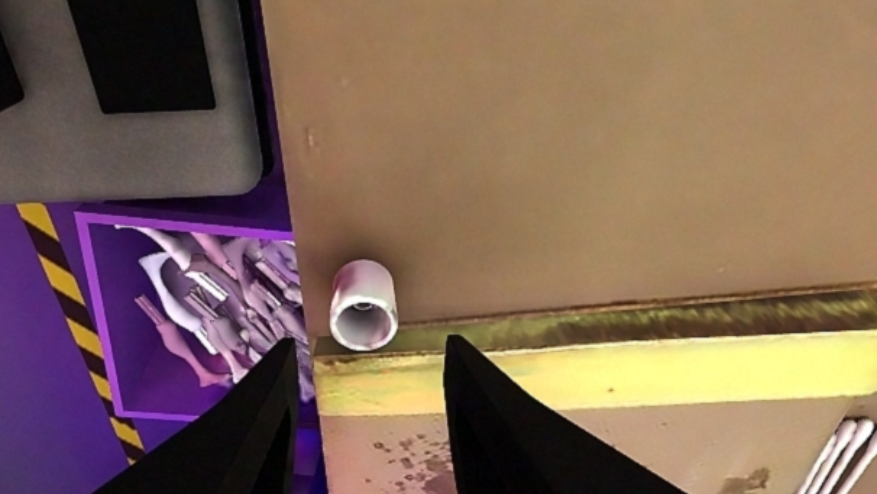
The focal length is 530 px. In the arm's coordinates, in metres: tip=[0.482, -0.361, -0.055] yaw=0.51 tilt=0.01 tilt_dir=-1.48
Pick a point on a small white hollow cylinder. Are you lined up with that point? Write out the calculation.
Small white hollow cylinder: at (356, 284)
Going straight down, the gripper lands at: (369, 296)
Offset right in the image ≈ -0.002 m
Offset up in the image ≈ 0.008 m
Image right, in the arm's axes = (cos(yaw), sin(yaw)) = (cos(0.51), sin(0.51)) = (0.873, 0.488)
Image up, in the arm's axes = (-sin(yaw), cos(yaw)) = (-0.488, 0.873)
Move = offset right · image right + offset up · image up = -0.002 · (0.873, 0.488) + 0.008 · (-0.488, 0.873) = (-0.006, 0.006) m
Target = tip + move = (0.482, -0.361) + (-0.006, 0.006) = (0.476, -0.355) m
Length of the move = √((-0.006)² + 0.006²) = 0.008 m
Lined up (within 0.02 m)? 0.008 < 0.02, so yes
